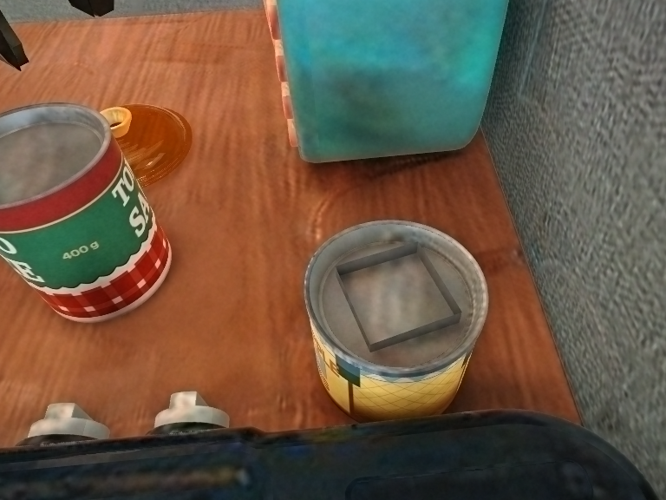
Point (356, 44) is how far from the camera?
21.5 cm
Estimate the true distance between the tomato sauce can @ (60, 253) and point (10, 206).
3.0 cm
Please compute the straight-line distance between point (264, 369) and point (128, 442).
7.0 cm
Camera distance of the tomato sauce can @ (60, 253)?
20.2 cm
